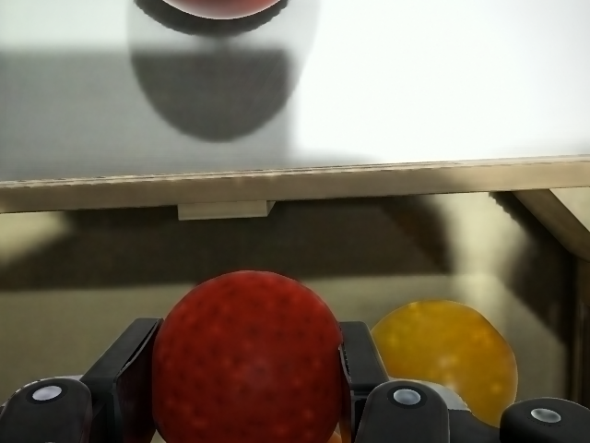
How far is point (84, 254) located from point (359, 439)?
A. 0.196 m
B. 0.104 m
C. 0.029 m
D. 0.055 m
A

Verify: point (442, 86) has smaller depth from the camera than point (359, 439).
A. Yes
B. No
B

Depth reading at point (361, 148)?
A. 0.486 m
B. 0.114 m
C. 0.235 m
C

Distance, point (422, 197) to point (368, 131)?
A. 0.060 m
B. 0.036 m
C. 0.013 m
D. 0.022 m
B

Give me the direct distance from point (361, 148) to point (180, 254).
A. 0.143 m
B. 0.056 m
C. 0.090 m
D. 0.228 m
C

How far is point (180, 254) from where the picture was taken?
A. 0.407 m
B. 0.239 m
B

